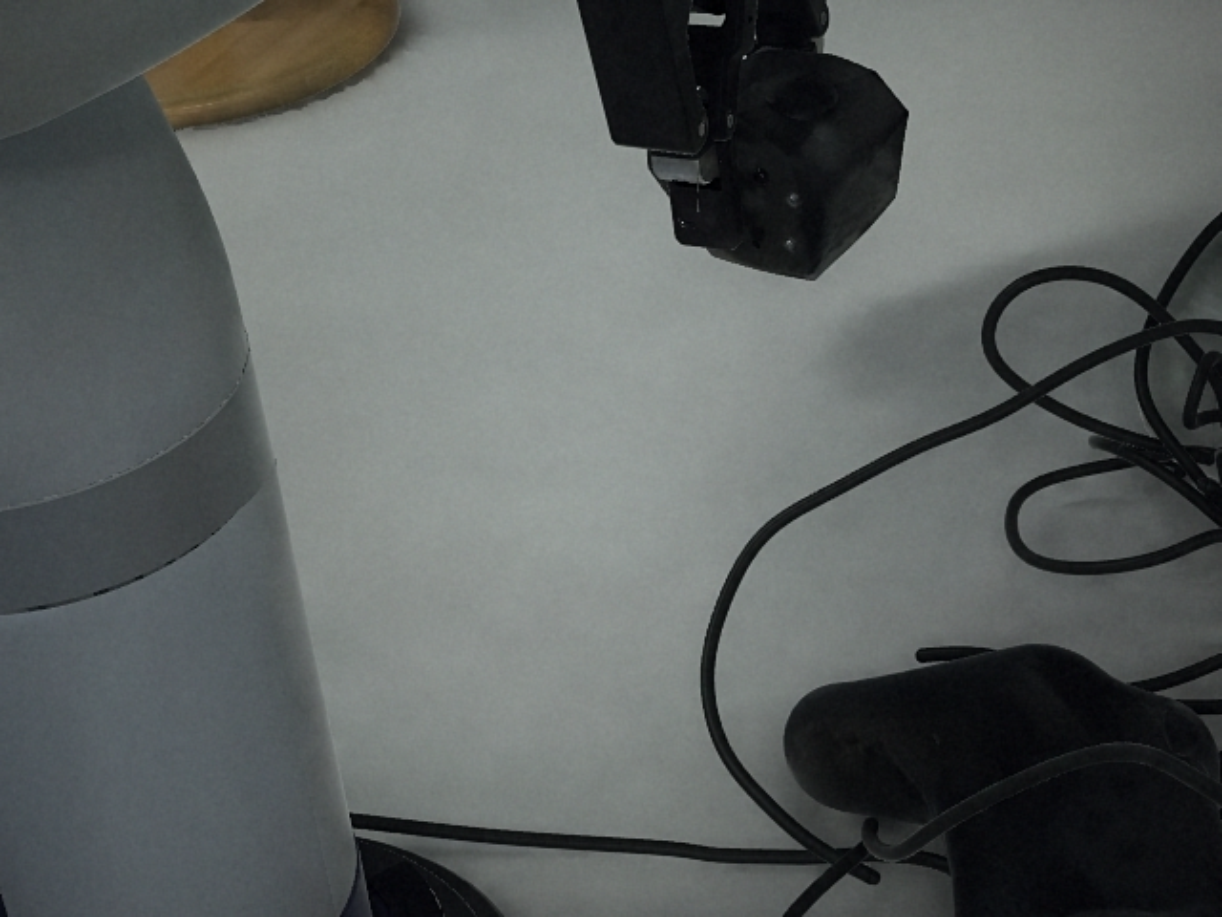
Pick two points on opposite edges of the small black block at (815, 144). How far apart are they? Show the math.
Actual size: about 7.1 cm
Edge pixels: (791, 276), (832, 53)
Size in pixels = sqrt((832 - 791)^2 + (276 - 53)^2) = 227 px
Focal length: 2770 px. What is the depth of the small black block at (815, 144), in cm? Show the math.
Depth = focal length * actual size / size in pixels = 2770 * 7.1 / 227 = 86.6 cm
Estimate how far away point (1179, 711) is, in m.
0.655
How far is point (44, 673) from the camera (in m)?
0.522
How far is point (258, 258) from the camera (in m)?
0.990
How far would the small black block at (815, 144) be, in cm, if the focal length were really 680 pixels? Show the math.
Depth = focal length * actual size / size in pixels = 680 * 7.1 / 227 = 21.3 cm
